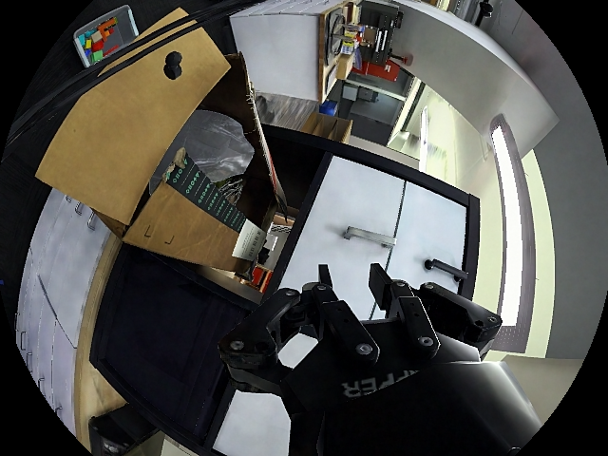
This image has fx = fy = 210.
How far do you reckon the spot at pixel [127, 271] is from the spot at pixel [240, 406]? Give it in millimeters. Leave out the unit.
=> 388
Please report the distance between the lens and the spot at pixel [352, 270]. Give it in millimeters. Leave out the unit.
=> 356
Give me the depth of the spot at pixel [199, 209]. Give it in millimeters. Leave out the unit.
=> 262
Tell me how far into the scene the spot at pixel [240, 406] sits, measured from the camera. Give it in millimeters. Leave out the unit.
=> 275
Does the spot at pixel [138, 162] lie beyond 300 millimetres of the camera?
=> no
